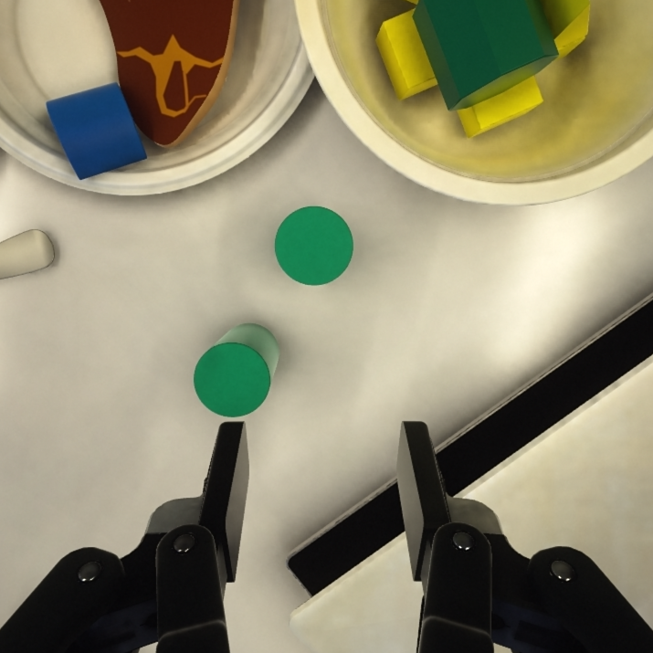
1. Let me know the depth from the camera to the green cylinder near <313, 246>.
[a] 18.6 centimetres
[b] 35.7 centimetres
[a]
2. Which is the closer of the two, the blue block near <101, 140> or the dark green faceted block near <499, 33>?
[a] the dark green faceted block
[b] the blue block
[a]
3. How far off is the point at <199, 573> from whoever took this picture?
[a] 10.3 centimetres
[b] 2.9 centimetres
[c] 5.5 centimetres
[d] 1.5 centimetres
[a]
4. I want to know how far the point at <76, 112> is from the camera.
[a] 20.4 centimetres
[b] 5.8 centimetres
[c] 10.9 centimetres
[a]
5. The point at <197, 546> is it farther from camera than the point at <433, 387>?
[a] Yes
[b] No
[b]
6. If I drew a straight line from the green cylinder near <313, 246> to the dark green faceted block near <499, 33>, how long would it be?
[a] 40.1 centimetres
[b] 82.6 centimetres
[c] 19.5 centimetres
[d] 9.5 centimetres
[d]
